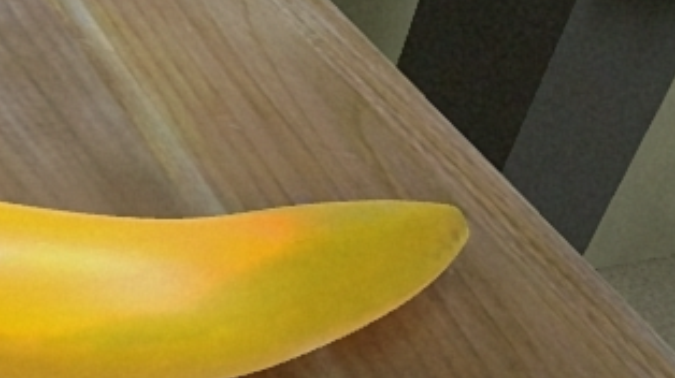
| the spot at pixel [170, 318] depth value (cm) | 20 |
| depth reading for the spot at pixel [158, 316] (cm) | 20 |
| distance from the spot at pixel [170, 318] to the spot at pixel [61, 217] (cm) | 3 |
